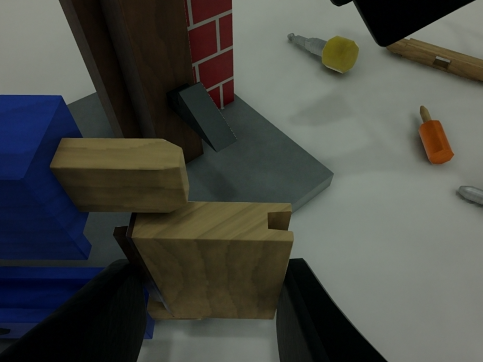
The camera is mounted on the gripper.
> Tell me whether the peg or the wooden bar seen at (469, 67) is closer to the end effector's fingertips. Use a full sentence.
Between the peg and the wooden bar seen at (469, 67), the closer to the fingers is the peg.
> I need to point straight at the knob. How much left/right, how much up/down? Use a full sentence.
To aim the arm at the knob, jog it 64 mm right and 48 mm up.
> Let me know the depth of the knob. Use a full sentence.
The estimated depth of the knob from the camera is 195 mm.
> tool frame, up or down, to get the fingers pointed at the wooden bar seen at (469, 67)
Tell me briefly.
It's up in the gripper's frame.
